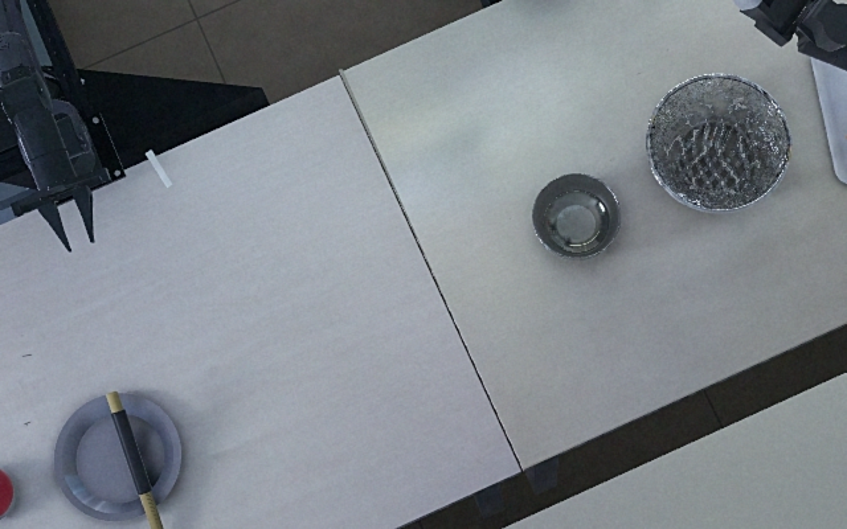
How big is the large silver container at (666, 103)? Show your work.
Real size ~ 21.8 cm
Edges: (645, 144), (791, 144)
Size in pixels = 791 - 645 = 146 px
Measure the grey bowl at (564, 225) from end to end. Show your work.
Real size ~ 13.7 cm
Edges: (545, 247), (608, 185)
Size in pixels = sqrt((608 - 545)**2 + (247 - 185)**2) = 88 px
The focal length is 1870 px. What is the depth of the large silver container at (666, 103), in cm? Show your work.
Depth = focal length * real size / size in pixels = 1870 * 21.8 / 146 = 279.2 cm
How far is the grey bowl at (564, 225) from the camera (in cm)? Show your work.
Depth = focal length * real size / size in pixels = 1870 * 13.7 / 88 = 291.1 cm
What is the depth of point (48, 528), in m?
2.851
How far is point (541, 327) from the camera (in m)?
2.864
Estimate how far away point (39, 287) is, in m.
2.937
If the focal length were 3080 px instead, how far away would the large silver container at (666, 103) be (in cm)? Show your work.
Depth = focal length * real size / size in pixels = 3080 * 21.8 / 146 = 459.9 cm
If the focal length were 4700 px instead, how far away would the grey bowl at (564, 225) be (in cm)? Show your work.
Depth = focal length * real size / size in pixels = 4700 * 13.7 / 88 = 731.7 cm
